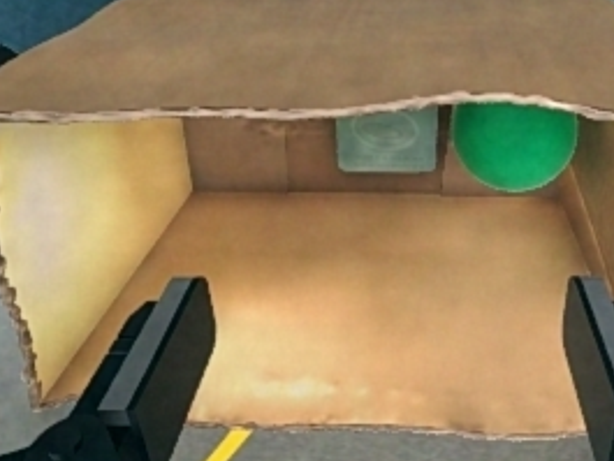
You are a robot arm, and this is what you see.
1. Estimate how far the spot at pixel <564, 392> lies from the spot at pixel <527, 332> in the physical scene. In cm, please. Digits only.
3.1
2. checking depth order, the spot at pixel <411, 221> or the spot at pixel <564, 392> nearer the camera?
spot at pixel <564, 392>
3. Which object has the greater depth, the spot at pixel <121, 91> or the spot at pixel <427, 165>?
spot at pixel <427, 165>
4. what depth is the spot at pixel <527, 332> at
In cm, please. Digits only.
25.6
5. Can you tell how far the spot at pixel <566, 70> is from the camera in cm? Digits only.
16.5
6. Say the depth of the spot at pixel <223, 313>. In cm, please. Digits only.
28.3
